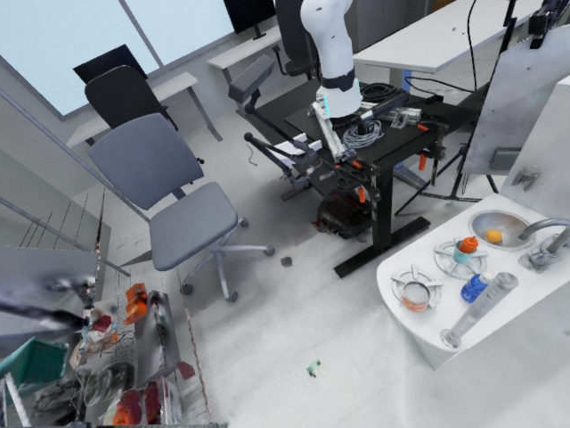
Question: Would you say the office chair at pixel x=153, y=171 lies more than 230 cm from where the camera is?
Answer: nope

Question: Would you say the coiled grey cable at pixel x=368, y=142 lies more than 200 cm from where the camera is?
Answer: nope

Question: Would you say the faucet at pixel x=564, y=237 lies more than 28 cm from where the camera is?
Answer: yep

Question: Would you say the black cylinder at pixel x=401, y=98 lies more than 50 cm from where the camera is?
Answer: yep

